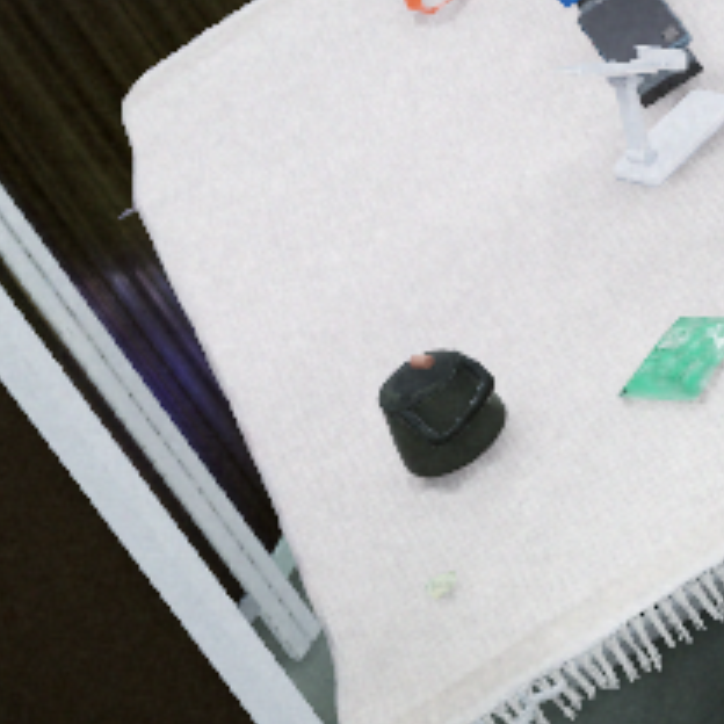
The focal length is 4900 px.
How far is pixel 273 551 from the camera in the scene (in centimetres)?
527.9

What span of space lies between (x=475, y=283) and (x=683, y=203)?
201 mm

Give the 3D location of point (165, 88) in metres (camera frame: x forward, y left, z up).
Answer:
(4.758, 0.191, 0.266)

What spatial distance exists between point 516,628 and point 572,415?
0.26 meters

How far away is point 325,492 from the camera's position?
12.998ft

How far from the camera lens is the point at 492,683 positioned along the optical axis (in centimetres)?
360.3

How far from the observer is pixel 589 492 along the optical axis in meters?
3.74

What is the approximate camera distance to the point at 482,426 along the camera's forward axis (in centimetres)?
385.8

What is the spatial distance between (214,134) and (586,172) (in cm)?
57.5

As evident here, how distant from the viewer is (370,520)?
3887 millimetres

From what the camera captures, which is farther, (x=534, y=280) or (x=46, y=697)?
(x=534, y=280)

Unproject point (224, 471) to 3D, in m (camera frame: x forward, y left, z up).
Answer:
(5.235, 0.147, -0.117)

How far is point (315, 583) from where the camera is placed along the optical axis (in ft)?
12.66

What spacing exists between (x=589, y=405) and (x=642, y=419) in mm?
71

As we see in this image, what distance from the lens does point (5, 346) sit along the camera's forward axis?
3.09 m
